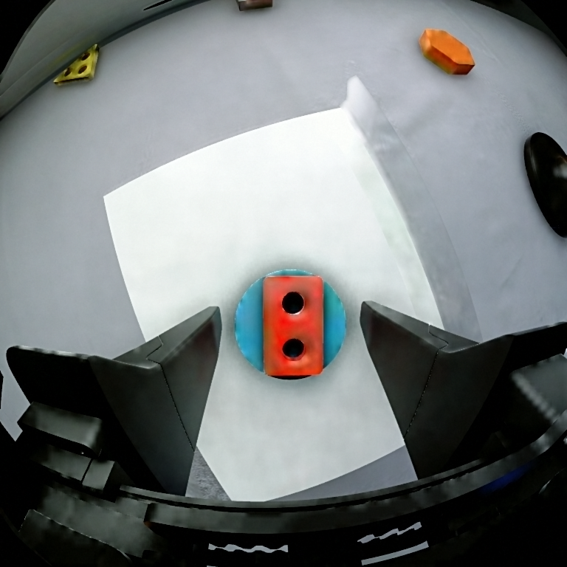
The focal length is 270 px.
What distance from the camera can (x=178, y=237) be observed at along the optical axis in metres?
0.137

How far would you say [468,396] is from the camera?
0.048m

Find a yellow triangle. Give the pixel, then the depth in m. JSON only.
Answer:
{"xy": [85, 62], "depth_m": 0.134}

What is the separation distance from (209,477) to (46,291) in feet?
0.519

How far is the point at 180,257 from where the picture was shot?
0.137 meters

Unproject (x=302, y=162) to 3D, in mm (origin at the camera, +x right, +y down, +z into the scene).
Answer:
(10, -67, 141)

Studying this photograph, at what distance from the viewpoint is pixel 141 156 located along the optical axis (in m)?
0.139

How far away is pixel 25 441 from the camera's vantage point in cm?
3.3

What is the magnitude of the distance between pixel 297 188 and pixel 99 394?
0.131 m

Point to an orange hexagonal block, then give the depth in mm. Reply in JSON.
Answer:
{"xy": [449, 50], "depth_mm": 135}

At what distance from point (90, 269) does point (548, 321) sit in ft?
1.086

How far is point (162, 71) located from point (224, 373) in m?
0.209

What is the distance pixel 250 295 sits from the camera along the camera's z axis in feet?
0.403

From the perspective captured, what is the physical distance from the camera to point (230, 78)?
0.143 metres

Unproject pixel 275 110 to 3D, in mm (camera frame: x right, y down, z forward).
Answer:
(-5, -105, 143)

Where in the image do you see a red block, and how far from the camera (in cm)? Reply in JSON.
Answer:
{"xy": [313, 324], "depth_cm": 11.6}

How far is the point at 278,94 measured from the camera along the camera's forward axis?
14.3 cm
